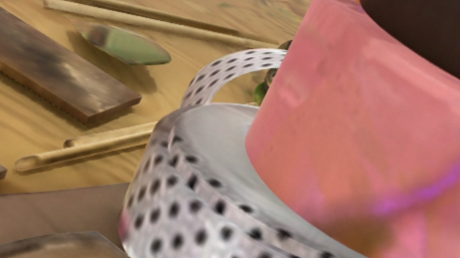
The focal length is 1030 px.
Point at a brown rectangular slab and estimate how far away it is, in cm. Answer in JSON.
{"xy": [40, 60], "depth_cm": 28.9}
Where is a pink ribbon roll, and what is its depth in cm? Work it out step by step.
Pixel: (457, 206)
Edges: (351, 249), (451, 75)
Apparent span = √((451 - 351)² + (249 - 75)²) = 201 px
Physical span ≈ 3.9 cm
Depth = focal length · physical span / apparent span = 1030 · 3.9 / 201 = 20.0 cm
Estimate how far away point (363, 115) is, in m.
0.20
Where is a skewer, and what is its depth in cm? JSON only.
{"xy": [111, 143], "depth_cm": 26.4}
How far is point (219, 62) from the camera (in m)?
0.26
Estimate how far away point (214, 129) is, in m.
0.23
